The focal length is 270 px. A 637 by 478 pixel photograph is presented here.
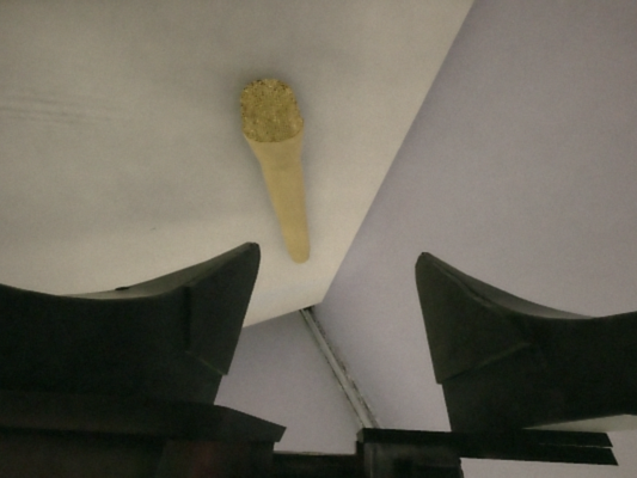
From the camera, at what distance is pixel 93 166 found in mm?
212

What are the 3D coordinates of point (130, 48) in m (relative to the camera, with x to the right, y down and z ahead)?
(-0.114, -0.117, 0.177)

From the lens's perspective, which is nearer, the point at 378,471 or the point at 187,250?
the point at 378,471

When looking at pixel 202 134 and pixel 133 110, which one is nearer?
pixel 133 110

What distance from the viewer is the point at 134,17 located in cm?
16.8

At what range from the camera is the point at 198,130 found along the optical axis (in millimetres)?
227

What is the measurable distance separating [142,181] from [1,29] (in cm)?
10.4

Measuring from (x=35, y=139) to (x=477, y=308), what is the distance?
264mm

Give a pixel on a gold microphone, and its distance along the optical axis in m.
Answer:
(285,184), 0.254 m

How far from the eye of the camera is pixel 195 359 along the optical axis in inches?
3.80

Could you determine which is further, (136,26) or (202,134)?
(202,134)

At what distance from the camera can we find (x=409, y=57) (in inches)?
10.59

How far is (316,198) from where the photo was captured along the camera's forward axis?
1.138 ft

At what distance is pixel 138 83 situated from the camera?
19.0 cm

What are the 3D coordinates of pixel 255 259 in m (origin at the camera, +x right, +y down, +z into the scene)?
(-0.032, 0.011, 0.144)

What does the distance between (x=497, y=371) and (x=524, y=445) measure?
0.016 meters

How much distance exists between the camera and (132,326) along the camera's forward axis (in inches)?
2.64
